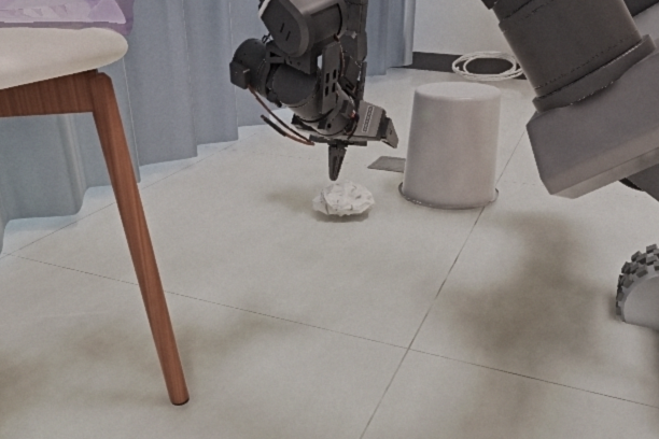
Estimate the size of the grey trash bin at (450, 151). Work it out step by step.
Actual span ~ 29.2 cm
Edge pixels: (447, 209), (452, 81)
Apparent span = sqrt((452 - 447)**2 + (209 - 81)**2) = 128 px
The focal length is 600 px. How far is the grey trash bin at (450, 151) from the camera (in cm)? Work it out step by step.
Depth = focal length * actual span / apparent span = 600 * 29.2 / 128 = 136.9 cm
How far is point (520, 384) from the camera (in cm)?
77.4
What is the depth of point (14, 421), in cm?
73.4
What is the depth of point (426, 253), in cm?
112.8
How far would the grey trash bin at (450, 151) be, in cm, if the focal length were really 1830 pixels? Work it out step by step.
Depth = focal length * actual span / apparent span = 1830 * 29.2 / 128 = 417.5 cm
